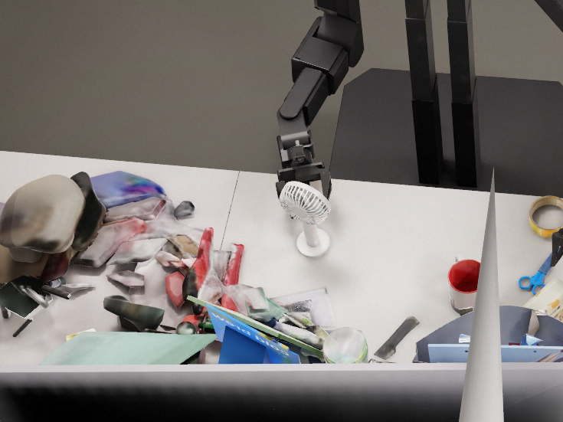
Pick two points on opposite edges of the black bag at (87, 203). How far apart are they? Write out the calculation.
Actual size ≈ 15.5 cm
Edges: (87, 173), (88, 246)
Apparent size = √((88 - 87)² + (246 - 173)²) = 73 px
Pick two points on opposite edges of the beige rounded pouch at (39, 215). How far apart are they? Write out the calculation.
Actual size ≈ 15.8 cm
Edges: (28, 182), (53, 252)
Apparent size = √((53 - 28)² + (252 - 182)²) = 74 px
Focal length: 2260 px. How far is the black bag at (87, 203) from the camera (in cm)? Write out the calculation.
Distance from the camera = focal length · actual size / apparent size = 2260 · 15.5 / 73 = 479.9 cm
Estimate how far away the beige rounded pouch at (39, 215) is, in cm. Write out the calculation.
Distance from the camera = focal length · actual size / apparent size = 2260 · 15.8 / 74 = 482.5 cm
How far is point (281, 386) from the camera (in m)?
4.400
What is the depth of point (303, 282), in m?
4.776
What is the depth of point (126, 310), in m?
4.680
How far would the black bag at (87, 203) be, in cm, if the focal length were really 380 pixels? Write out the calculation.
Distance from the camera = focal length · actual size / apparent size = 380 · 15.5 / 73 = 80.7 cm
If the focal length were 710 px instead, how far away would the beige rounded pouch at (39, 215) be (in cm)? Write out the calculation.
Distance from the camera = focal length · actual size / apparent size = 710 · 15.8 / 74 = 151.6 cm
